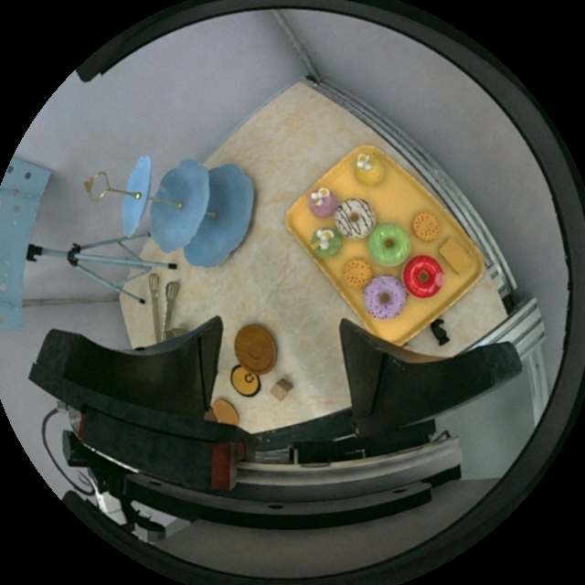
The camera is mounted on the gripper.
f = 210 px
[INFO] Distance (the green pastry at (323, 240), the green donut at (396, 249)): 4.5 inches
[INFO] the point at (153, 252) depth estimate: 24.4 inches
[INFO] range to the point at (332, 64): 11.6 inches
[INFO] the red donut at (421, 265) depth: 10.7 inches
